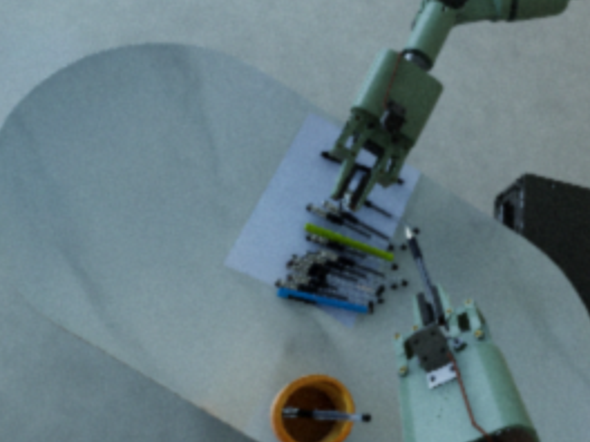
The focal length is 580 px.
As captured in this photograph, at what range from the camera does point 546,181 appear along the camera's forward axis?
1.106 meters

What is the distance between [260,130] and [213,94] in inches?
3.62

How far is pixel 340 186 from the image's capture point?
72.0 centimetres

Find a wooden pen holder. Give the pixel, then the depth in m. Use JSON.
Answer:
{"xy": [302, 396], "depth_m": 0.791}

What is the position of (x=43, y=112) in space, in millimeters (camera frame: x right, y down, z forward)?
(-353, -153, 910)

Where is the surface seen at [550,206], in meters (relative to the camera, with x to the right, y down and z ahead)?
(0.504, -0.030, 1.087)

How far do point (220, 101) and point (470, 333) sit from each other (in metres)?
0.612

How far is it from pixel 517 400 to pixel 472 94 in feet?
4.458

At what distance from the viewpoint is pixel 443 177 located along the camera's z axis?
59.45 inches

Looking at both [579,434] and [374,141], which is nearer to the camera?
[374,141]

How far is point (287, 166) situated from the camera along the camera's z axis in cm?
93.0

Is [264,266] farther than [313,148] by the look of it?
No

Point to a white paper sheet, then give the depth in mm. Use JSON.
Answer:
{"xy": [296, 193], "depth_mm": 916}

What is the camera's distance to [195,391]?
2.611 feet

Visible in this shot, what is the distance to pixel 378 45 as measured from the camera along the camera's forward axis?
1629 mm

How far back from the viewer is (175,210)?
0.883 m

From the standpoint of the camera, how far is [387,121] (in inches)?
27.81
